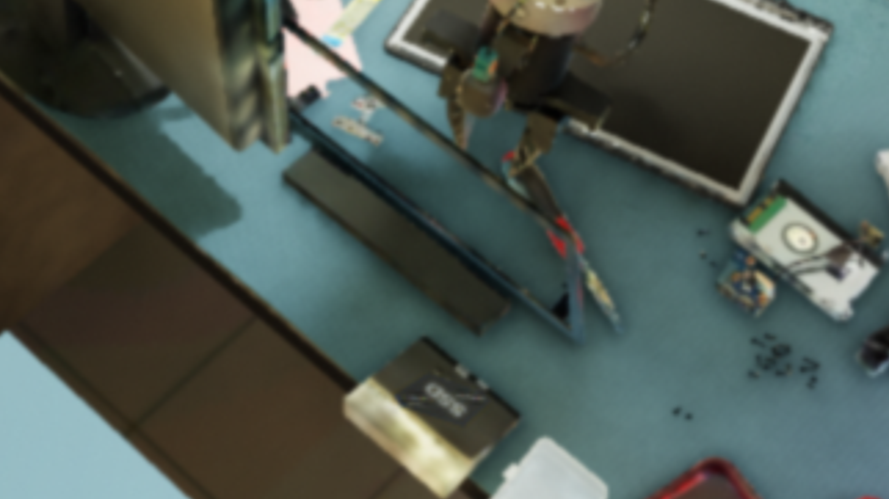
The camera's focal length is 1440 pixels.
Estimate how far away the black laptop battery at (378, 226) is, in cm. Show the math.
Real span ≈ 20.8 cm
Edges: (295, 160), (496, 321)
Apparent span = √((496 - 295)² + (321 - 160)²) = 258 px
Depth = focal length · real span / apparent span = 1440 · 20.8 / 258 = 116.1 cm
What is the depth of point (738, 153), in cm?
117.0
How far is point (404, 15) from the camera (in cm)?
121.7
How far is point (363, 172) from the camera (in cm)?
113.9
